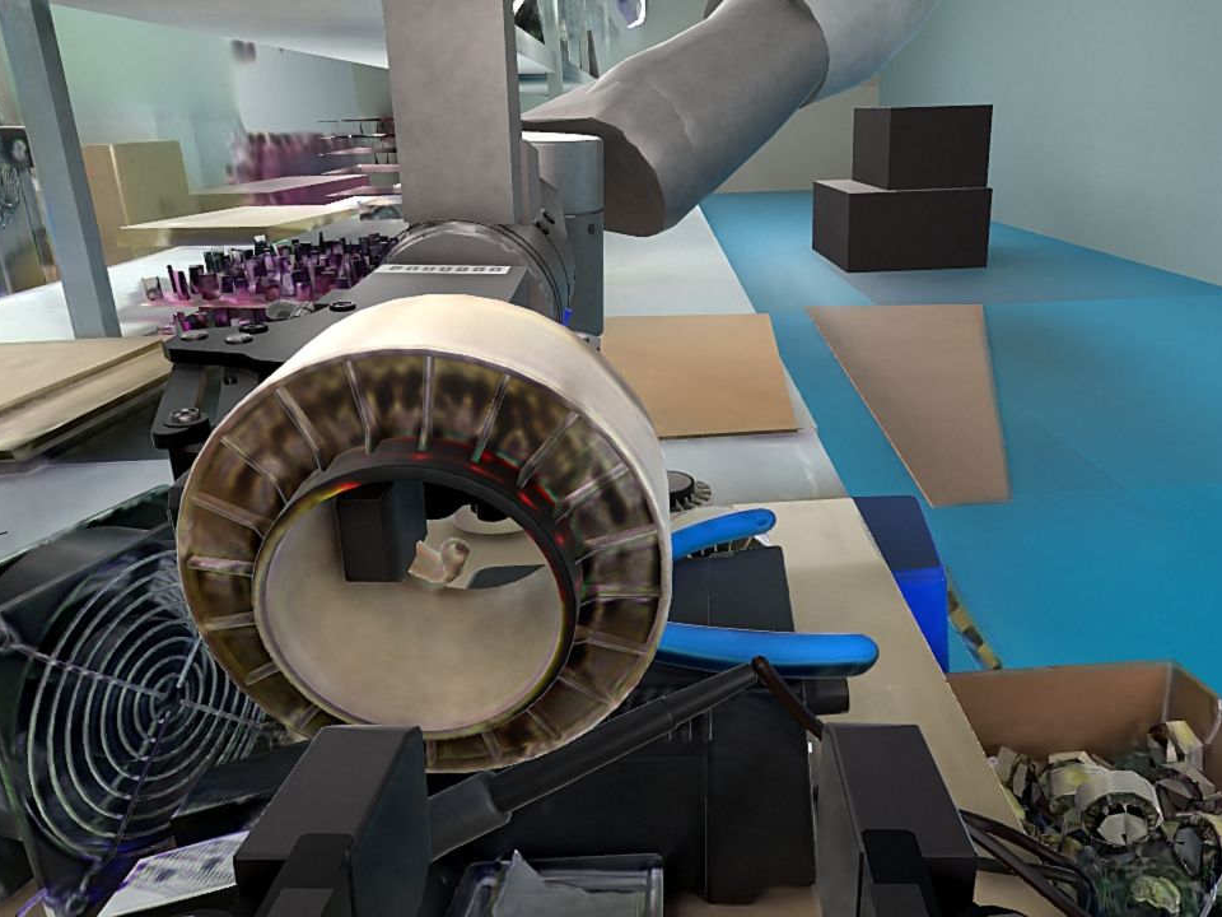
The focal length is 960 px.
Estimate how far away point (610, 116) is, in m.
0.39
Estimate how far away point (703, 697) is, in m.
0.28
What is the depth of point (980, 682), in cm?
105.5
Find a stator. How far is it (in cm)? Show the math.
Pixel: (423, 660)
Opposite edges: (256, 704), (627, 382)
Apparent size = √((627 - 256)² + (704 - 382)²) = 491 px
Physical size ≈ 7.2 cm
Depth = focal length · physical size / apparent size = 960 · 7.2 / 491 = 14.1 cm
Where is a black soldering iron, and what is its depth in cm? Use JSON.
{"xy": [462, 803], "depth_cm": 28.2}
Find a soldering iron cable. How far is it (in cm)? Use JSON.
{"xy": [1038, 881], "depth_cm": 30.5}
